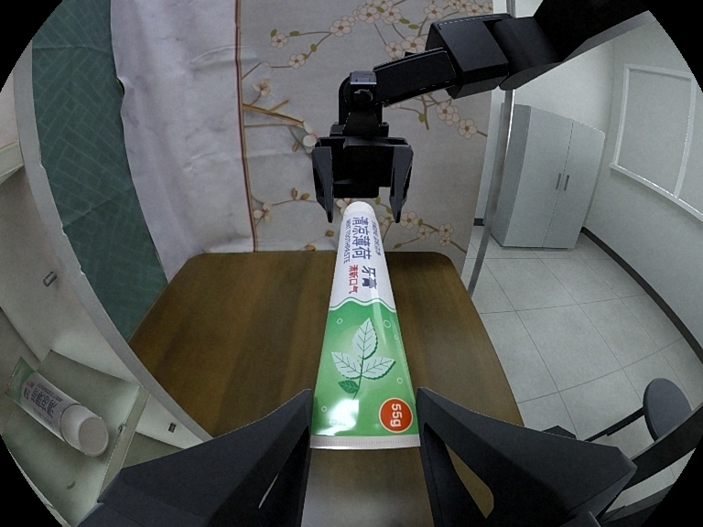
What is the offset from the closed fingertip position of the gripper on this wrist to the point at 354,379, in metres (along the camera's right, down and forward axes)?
(-0.004, -0.008, 0.005)

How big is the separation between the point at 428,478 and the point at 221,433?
28.2 cm

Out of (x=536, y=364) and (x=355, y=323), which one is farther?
(x=536, y=364)

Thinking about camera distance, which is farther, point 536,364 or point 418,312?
point 536,364

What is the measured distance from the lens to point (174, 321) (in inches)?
15.44

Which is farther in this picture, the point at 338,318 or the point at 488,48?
the point at 488,48

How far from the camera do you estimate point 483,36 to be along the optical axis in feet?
0.786

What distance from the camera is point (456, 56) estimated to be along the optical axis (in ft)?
0.834

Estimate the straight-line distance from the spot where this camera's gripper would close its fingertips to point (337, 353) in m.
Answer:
0.024

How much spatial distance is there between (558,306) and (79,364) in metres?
2.079

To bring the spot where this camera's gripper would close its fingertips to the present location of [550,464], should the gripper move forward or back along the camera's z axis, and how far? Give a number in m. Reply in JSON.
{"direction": "back", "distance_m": 0.066}

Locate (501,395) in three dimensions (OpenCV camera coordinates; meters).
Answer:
(0.193, 0.171, 0.282)

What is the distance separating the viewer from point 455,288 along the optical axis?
0.470 m

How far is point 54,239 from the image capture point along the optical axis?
0.217 feet

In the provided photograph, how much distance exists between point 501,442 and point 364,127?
0.289 meters

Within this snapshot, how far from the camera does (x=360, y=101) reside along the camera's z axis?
224 millimetres

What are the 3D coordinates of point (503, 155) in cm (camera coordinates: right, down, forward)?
(36.1, -25.5, 53.3)

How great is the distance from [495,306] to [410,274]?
1255 millimetres

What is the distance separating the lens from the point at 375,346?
10.8 cm

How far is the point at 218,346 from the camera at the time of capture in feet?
1.171

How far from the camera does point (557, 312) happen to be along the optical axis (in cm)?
138.2

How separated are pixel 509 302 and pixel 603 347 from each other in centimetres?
74.1

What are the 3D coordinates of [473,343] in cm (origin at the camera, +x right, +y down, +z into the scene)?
(18.1, 11.9, 36.0)

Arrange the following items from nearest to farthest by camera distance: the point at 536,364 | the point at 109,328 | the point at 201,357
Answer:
the point at 109,328 < the point at 201,357 < the point at 536,364

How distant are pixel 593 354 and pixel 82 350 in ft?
6.298

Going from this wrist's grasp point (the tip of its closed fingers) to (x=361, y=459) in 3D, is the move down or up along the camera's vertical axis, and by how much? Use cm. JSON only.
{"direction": "down", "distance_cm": 15.3}

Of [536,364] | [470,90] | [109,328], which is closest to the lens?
[109,328]
